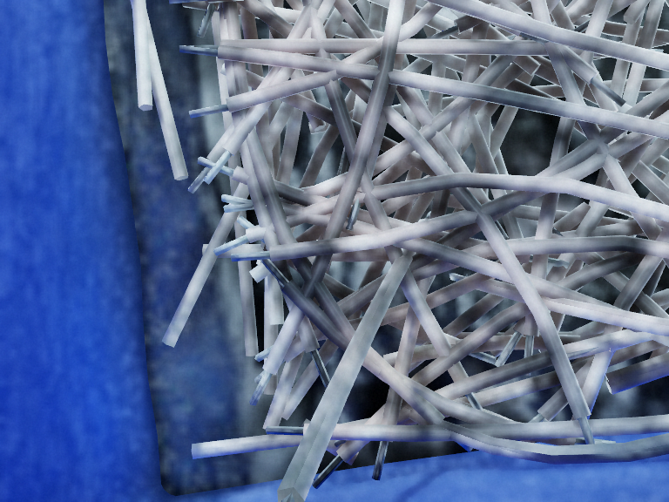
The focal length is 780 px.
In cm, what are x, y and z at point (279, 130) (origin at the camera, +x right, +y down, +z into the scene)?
(-0.6, -1.4, 9.1)

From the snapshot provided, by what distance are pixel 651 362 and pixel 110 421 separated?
0.06 metres

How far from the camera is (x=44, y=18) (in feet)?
0.28

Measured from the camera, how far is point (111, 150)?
0.332 feet

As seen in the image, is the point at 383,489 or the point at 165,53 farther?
the point at 165,53

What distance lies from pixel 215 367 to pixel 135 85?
0.129 ft

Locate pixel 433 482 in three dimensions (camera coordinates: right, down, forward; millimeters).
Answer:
(9, 22, 74)

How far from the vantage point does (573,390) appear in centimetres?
7.5

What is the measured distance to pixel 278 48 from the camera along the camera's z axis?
84mm

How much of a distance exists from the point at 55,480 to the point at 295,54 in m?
0.05

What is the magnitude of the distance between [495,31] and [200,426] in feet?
0.20

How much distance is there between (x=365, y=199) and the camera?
8.3 cm

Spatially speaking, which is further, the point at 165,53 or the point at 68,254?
the point at 165,53

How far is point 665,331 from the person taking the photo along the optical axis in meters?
0.07

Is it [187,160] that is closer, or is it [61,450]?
[61,450]

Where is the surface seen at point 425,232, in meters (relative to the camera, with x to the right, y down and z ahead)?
(0.010, -0.002, 0.081)

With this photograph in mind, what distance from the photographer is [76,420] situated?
0.248ft

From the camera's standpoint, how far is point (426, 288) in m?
0.08

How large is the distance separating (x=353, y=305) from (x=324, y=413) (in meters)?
0.03

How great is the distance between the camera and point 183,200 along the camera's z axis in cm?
10.3

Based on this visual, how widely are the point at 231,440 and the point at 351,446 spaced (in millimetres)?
14
